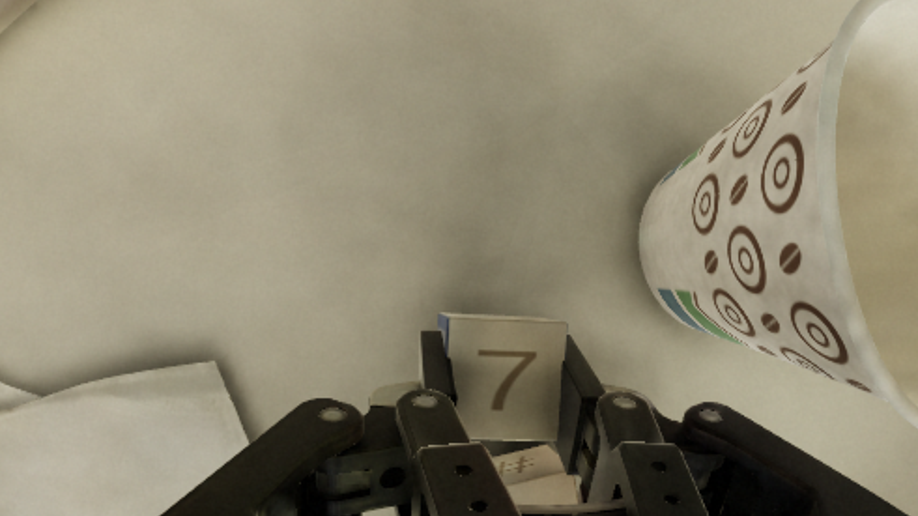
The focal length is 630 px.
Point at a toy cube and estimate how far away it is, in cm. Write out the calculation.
Location: (526, 389)
Endpoints: (497, 439), (503, 316)
Size in the image = sqrt((503 - 497)**2 + (439 - 316)**2) = 123 px
Physical size ~ 3.0 cm
Depth = focal length * physical size / size in the image = 630 * 3.0 / 123 = 15.4 cm
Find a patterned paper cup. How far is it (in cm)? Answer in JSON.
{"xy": [864, 195], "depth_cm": 15.0}
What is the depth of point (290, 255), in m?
0.193
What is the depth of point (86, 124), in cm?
19.1
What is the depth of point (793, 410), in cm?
19.6
